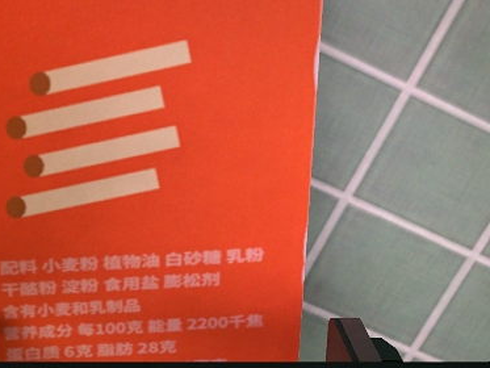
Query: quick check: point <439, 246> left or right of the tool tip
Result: Right, that's it.
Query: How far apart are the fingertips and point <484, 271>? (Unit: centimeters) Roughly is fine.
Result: Something like 12cm.
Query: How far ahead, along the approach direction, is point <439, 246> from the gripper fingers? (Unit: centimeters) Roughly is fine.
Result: About 5cm.
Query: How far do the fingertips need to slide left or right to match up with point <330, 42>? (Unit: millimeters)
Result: Estimate: 51mm right.
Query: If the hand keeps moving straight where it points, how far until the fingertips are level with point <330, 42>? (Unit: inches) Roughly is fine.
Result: Something like 2in.
